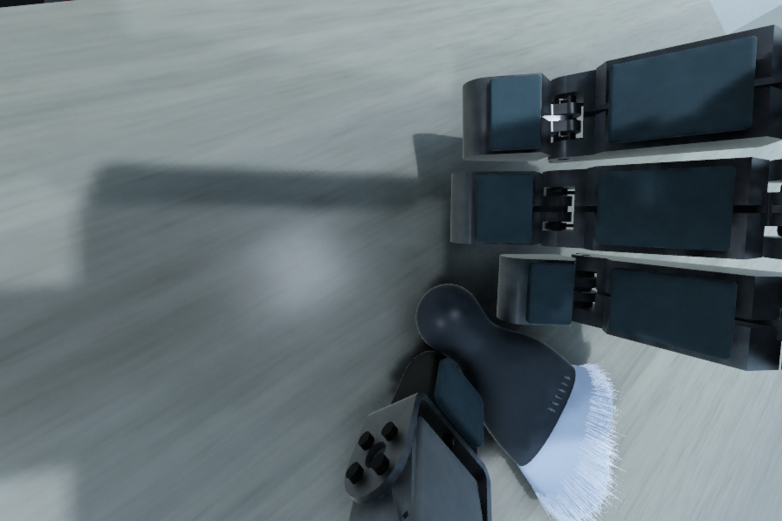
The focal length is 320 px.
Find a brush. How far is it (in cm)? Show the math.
Pixel: (553, 425)
Edge pixels: (486, 428), (575, 364)
Size in the image = √((575 − 486)² + (428 − 364)²) = 110 px
Actual size ≈ 4.3 cm
Depth = focal length × actual size / size in the image = 320 × 4.3 / 110 = 12.5 cm
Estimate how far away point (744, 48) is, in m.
0.08
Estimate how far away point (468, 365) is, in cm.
11.2
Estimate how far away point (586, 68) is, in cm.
19.7
